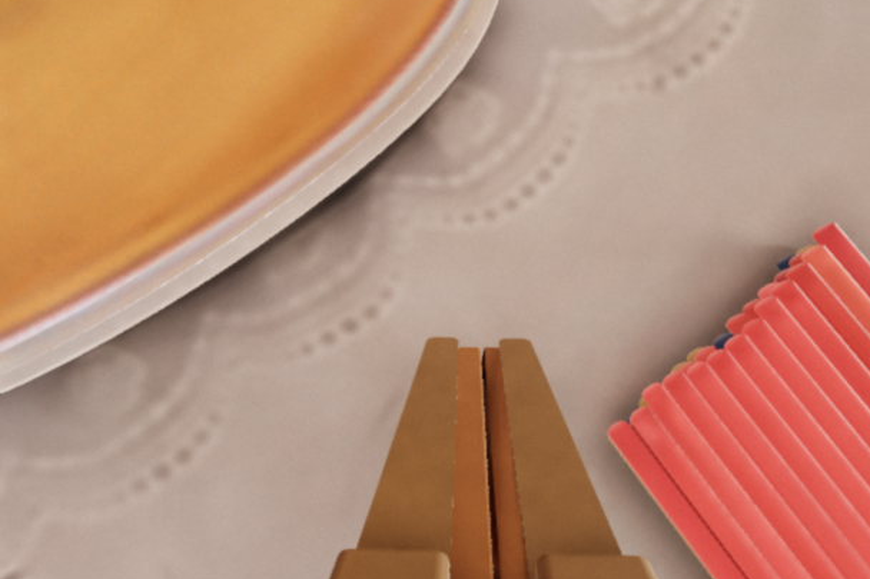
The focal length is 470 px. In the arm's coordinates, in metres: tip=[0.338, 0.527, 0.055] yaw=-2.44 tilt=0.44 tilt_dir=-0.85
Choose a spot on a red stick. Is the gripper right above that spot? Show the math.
Red stick: at (783, 525)
Where the gripper would land: (474, 353)
Error right in the image: about 0.062 m
Error up in the image: about -0.032 m
Image right, in the arm's axes = (cos(yaw), sin(yaw)) = (cos(-2.44), sin(-2.44)) = (-0.764, -0.645)
Image up, in the arm's axes = (-sin(yaw), cos(yaw)) = (0.645, -0.764)
Move = error right * image right + error up * image up = 0.062 * (-0.764, -0.645) + (-0.032) * (0.645, -0.764) = (-0.068, -0.016) m
Goal = tip + move = (0.338, 0.527) + (-0.068, -0.016) = (0.270, 0.511) m
Length of the move = sqrt((-0.068)^2 + (-0.016)^2) = 0.070 m
Lined up (within 0.02 m)? 0.070 >= 0.02, so no
